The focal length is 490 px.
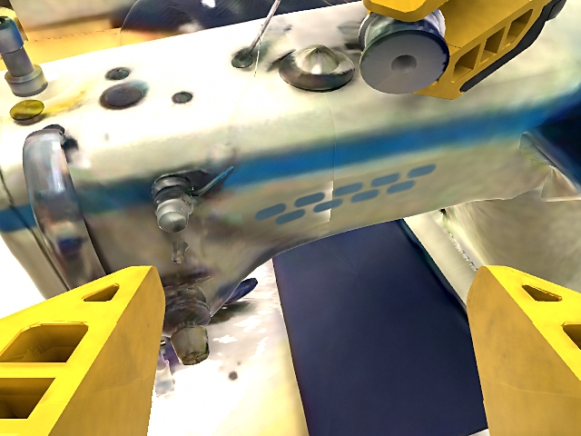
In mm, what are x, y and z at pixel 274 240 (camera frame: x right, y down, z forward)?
(-8, 11, 244)

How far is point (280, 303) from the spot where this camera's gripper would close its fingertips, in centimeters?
30.3

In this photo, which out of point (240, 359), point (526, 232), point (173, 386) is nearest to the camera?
point (526, 232)

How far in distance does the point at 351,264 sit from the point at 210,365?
146 mm

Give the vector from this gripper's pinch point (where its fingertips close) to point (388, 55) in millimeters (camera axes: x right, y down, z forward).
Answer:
(19, -54, 14)

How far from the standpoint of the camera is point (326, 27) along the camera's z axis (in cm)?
24.5

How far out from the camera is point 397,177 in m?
0.241

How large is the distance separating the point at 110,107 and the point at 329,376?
9.74 inches

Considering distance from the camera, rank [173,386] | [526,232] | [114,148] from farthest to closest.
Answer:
1. [173,386]
2. [526,232]
3. [114,148]

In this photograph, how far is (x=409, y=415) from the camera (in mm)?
340

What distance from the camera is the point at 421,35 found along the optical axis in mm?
115

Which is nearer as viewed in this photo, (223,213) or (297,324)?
(223,213)

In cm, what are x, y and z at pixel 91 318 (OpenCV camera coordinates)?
(-3.4, 1.7, 8.3)

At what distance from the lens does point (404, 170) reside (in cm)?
23.8

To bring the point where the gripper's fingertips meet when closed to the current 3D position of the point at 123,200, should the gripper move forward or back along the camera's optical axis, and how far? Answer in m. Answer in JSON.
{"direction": "forward", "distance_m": 0.094}

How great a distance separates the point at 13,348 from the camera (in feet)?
0.257

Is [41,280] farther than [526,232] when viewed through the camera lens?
No

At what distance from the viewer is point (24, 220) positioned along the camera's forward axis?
0.646ft

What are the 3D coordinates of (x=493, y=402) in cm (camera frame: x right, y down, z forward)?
(4.0, 3.7, 9.8)

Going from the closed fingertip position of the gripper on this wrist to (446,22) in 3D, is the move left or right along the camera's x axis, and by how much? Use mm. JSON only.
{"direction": "right", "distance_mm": 40}

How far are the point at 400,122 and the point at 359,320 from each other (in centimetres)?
21.6

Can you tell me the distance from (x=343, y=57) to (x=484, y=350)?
6.09 inches

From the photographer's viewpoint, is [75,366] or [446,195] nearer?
[75,366]

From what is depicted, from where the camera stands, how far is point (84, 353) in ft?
0.246

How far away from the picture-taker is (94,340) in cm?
7.8

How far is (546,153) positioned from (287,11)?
0.463 m

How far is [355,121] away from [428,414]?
23.1 cm
